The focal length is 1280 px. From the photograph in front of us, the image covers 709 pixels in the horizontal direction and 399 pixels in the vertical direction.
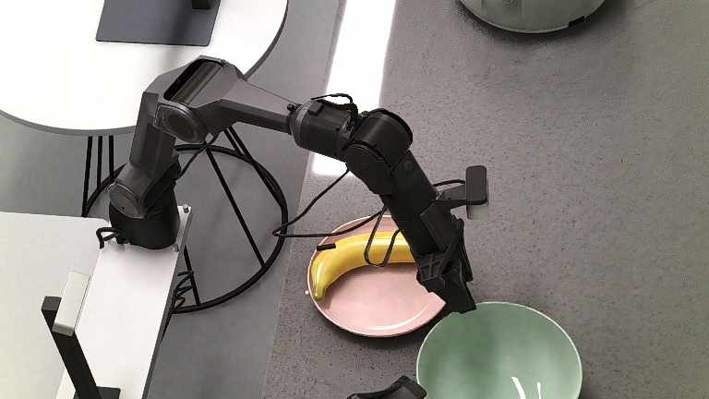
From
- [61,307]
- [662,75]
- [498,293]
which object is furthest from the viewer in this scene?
[662,75]

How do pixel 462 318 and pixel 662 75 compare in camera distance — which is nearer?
pixel 462 318

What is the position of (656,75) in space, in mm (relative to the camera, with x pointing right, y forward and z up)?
(442, 1868, 182)

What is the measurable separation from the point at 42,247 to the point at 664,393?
0.906 metres

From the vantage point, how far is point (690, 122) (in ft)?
5.934

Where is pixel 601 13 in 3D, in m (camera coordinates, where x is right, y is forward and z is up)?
(0.378, 1.954, 0.285)

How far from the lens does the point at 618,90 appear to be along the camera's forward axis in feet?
6.084

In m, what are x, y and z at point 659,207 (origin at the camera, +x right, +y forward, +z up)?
(0.411, 1.718, -0.011)

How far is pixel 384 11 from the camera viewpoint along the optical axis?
78.15 inches

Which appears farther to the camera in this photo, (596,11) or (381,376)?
(596,11)

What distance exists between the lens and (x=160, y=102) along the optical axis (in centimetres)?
150.0

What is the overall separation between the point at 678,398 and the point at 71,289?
0.736 meters

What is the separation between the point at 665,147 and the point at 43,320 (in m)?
0.901

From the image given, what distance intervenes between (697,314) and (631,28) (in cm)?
51.5

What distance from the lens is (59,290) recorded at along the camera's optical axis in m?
1.815

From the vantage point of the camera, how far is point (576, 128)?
1813 mm

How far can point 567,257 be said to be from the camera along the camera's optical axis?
5.499 feet

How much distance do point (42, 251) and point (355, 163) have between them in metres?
0.665

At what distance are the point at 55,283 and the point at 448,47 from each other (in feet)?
2.213

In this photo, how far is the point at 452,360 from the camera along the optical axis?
1551 millimetres

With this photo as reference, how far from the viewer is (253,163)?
263.4 centimetres

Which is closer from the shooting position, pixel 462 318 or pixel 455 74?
pixel 462 318

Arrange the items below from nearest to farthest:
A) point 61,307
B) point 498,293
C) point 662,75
point 61,307 < point 498,293 < point 662,75
